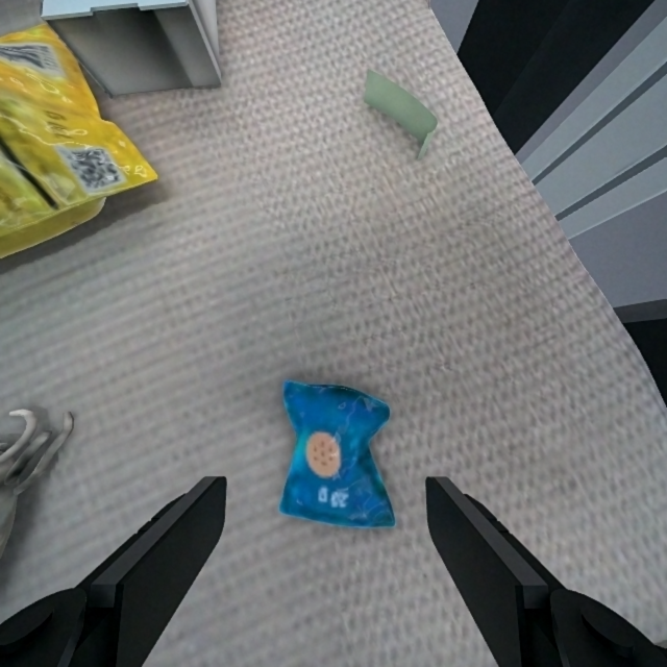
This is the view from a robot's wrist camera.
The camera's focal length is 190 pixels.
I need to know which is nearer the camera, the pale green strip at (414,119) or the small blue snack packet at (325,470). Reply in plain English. The small blue snack packet is nearer the lens.
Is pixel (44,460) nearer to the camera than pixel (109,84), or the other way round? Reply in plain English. It's pixel (44,460).
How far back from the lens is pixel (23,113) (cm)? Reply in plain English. Maybe 11.6 cm.
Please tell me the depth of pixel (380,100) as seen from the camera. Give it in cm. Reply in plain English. That's 15.4 cm.
